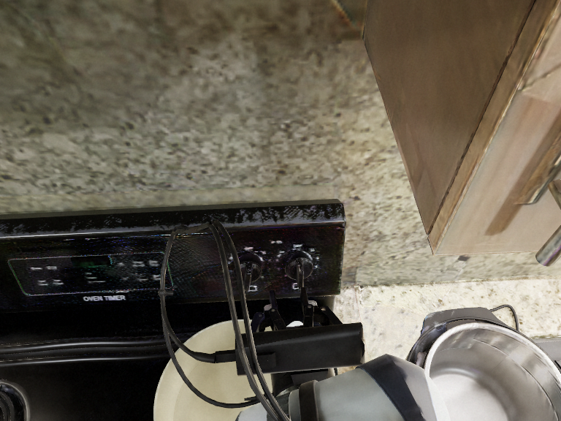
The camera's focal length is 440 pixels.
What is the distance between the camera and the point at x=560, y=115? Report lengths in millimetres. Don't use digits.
two hundred fourteen millimetres
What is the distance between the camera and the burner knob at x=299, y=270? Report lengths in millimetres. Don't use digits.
six hundred thirty-six millimetres
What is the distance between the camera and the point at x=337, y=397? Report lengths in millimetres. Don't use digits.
three hundred thirty millimetres
